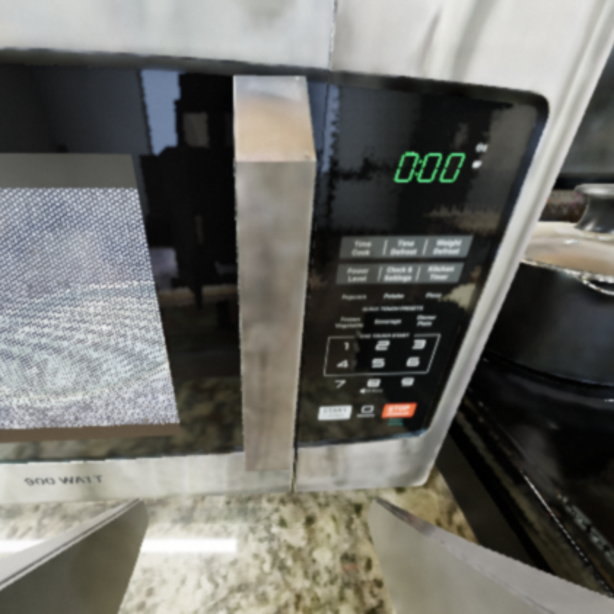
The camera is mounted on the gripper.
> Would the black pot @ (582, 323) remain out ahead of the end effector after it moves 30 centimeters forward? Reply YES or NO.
NO
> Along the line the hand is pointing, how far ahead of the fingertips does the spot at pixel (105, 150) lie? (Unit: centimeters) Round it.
The gripper's remaining advance to be level with the spot at pixel (105, 150) is 7 centimeters.
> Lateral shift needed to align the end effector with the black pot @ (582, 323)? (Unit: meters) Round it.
The left/right gap between the gripper fingers and the black pot @ (582, 323) measures 0.25 meters right.
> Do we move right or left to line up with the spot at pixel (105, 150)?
The spot at pixel (105, 150) lies to the gripper's left.
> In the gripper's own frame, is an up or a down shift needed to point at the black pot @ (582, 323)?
To aim directly at the black pot @ (582, 323), the end effector must shift, in its own frame, down.
